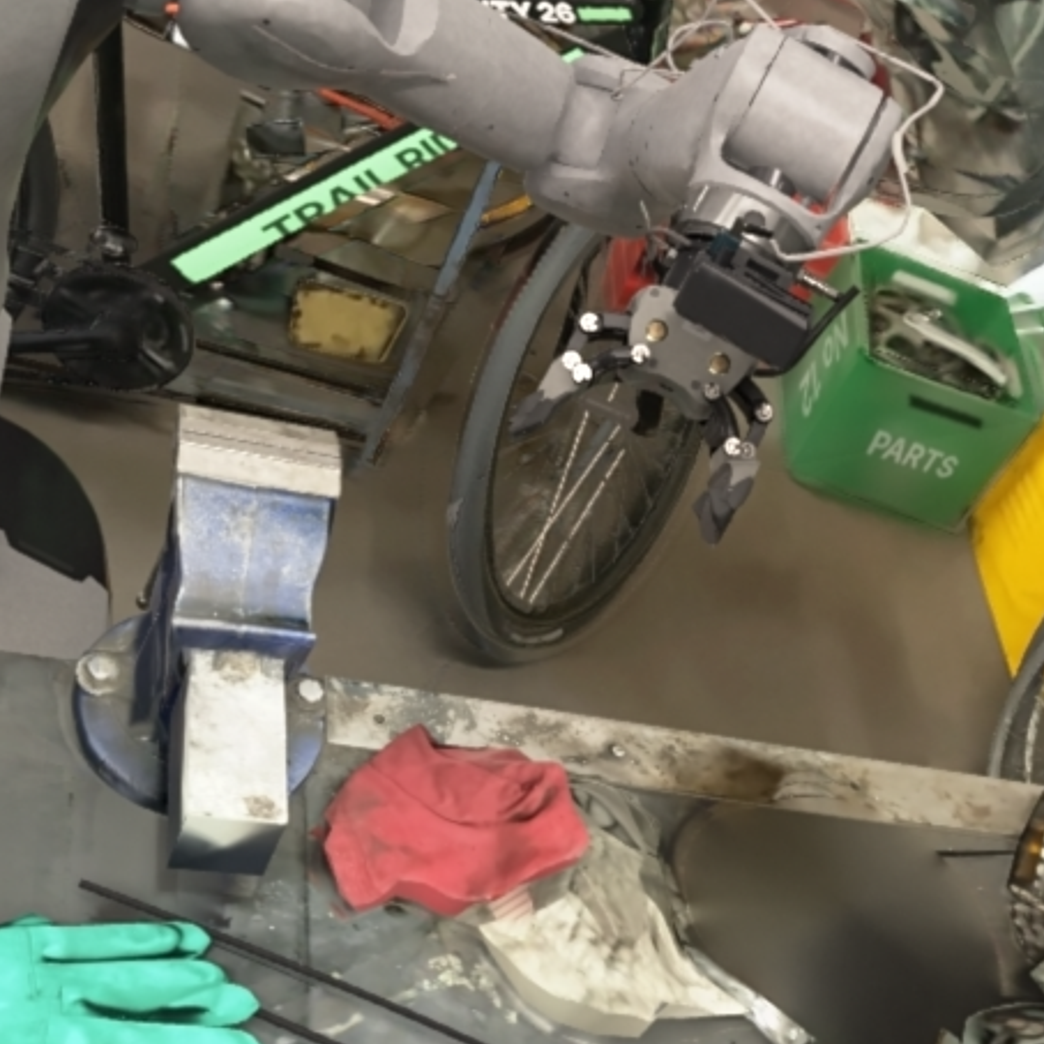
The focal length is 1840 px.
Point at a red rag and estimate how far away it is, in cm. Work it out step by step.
Pixel: (402, 798)
Edges: (330, 860), (564, 772)
Apparent size = √((564 - 330)² + (860 - 772)²) = 250 px
Physical size ≈ 14.6 cm
Distance = focal length · physical size / apparent size = 1840 · 14.6 / 250 = 107.5 cm
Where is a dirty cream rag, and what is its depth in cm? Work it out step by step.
Pixel: (604, 973)
Edges: (502, 969), (668, 891)
Apparent size = √((668 - 502)² + (969 - 891)²) = 183 px
Physical size ≈ 10.9 cm
Distance = focal length · physical size / apparent size = 1840 · 10.9 / 183 = 109.6 cm
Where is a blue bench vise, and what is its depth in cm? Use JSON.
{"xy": [254, 551], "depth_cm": 105.8}
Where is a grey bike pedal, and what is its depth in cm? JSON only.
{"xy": [1038, 860], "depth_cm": 132.4}
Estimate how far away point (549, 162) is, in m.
1.306
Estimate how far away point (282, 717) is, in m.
1.033
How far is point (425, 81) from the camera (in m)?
1.192
